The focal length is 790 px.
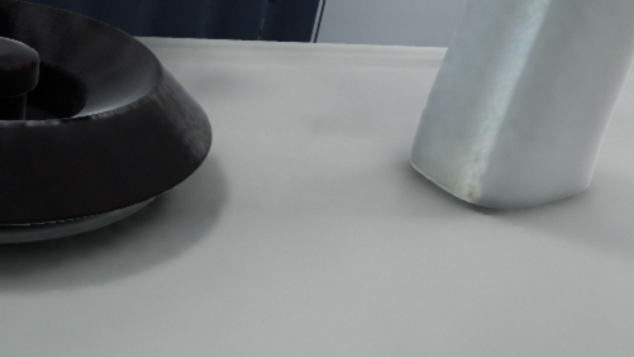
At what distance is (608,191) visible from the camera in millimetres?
327

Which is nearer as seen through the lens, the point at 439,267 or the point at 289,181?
the point at 439,267

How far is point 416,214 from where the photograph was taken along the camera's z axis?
0.891 ft

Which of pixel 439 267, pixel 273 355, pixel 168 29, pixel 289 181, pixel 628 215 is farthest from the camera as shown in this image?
pixel 168 29

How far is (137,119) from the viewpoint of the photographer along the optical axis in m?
0.217

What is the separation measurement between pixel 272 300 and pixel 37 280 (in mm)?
60

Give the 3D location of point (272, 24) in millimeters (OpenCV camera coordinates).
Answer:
(-85, -296, 1518)

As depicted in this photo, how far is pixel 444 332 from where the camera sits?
21.5 cm

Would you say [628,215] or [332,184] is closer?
[332,184]

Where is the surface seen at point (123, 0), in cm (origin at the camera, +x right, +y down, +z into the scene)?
(-32.5, -29.9, 131.2)

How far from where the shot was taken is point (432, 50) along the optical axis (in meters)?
0.447

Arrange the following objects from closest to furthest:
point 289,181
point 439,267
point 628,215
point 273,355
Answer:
point 273,355, point 439,267, point 289,181, point 628,215

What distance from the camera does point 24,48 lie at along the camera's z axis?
0.236 meters

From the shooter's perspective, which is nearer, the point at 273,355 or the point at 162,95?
the point at 273,355

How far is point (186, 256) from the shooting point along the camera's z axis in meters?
0.218

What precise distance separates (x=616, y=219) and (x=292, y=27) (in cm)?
125.9

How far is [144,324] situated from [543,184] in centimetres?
16.7

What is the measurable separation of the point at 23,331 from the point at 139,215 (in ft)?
0.199

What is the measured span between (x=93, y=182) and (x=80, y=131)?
0.047 ft

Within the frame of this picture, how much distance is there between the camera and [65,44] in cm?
26.8

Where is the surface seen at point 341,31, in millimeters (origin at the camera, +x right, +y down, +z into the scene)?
(50, -306, 1647)

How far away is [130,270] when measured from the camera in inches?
8.13

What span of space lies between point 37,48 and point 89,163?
8.6 centimetres
